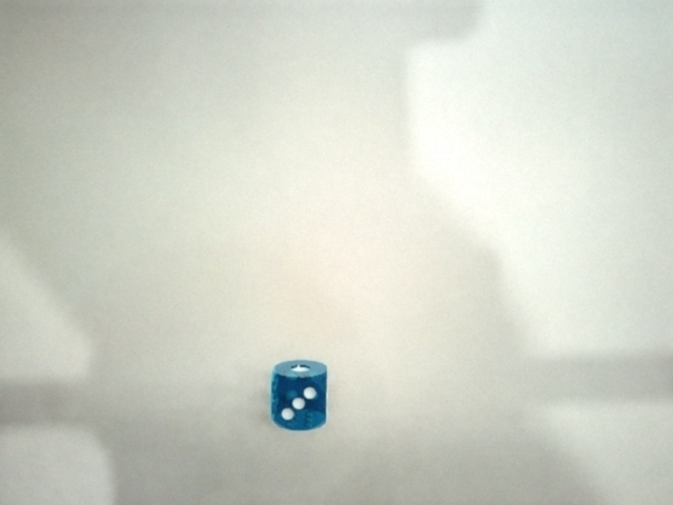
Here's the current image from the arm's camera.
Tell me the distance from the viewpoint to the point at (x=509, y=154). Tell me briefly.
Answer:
Looks like 14.7 cm.
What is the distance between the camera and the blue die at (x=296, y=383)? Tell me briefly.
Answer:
Around 14.2 cm.
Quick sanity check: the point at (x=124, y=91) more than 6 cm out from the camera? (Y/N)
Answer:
Y
